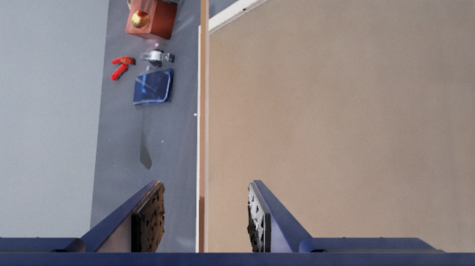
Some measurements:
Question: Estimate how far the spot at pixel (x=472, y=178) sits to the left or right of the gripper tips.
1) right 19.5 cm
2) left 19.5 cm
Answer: 1

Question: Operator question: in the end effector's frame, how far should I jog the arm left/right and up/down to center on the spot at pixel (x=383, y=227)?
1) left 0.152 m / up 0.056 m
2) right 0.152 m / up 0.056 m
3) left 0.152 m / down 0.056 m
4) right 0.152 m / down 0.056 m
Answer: 4

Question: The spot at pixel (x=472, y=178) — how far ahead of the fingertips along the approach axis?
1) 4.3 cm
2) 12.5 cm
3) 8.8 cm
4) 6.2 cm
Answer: 3

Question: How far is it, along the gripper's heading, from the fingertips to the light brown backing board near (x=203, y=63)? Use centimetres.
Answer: 0.8 cm

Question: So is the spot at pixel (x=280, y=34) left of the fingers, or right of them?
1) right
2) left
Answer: 1

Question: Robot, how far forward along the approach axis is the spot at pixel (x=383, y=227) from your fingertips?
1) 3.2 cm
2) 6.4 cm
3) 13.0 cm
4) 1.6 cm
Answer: 3

